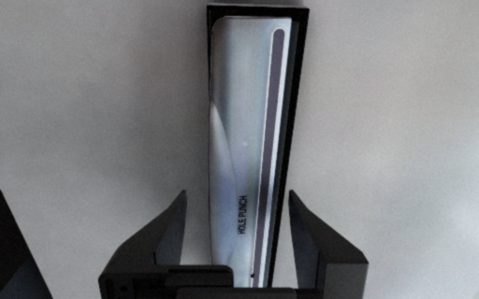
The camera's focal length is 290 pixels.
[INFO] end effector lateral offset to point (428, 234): Right 17.3 centimeters.
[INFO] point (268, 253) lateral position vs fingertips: Right 2.6 centimeters.
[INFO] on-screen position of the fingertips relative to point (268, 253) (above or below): Above.
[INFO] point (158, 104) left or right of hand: Left.
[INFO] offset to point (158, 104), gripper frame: Left 5.6 centimeters, up 6.5 centimeters, forward 1.6 centimeters.
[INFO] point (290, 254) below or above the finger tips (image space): Below.
